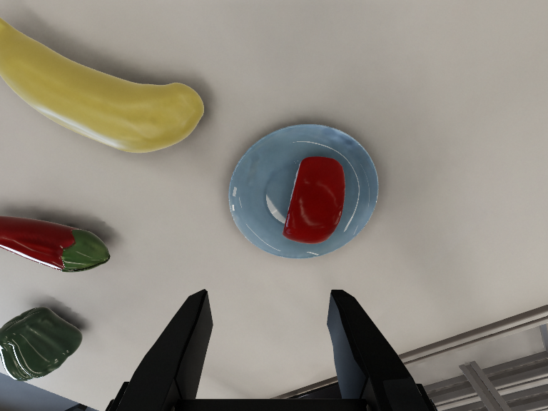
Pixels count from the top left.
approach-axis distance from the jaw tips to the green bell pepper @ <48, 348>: 3.9 cm
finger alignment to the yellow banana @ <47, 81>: 9.1 cm left; 9.6 cm up
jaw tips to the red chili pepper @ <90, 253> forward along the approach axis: 4.2 cm
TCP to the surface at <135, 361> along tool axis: 7.2 cm
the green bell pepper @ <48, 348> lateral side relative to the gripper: Left
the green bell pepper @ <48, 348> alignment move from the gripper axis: 18.5 cm left; 9.6 cm down
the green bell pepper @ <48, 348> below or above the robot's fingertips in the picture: Below
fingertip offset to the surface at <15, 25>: 12.2 cm left; 12.1 cm up; 5.6 cm forward
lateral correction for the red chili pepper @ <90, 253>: Left
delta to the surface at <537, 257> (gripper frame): 21.2 cm right; 2.5 cm down; 6.7 cm forward
